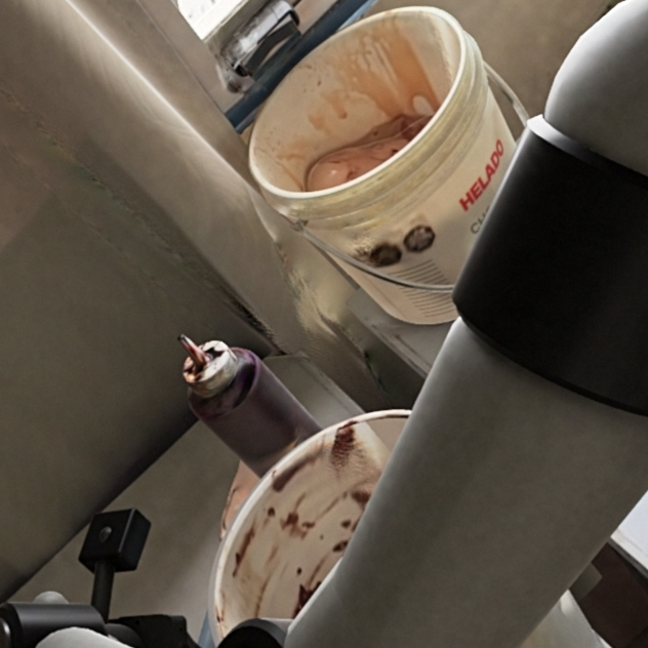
Determine whether the white ice cream tub seen at (403, 198) or point (559, 148) is closer to the camera.
Point (559, 148)

Would you say point (284, 509) or the window latch lever seen at (287, 38) is farther from the camera?
The window latch lever seen at (287, 38)

Given point (505, 421) and point (209, 523), return the one closer to the camera.
Point (505, 421)

Compared with point (448, 123), is point (513, 450) farther from the camera?
No

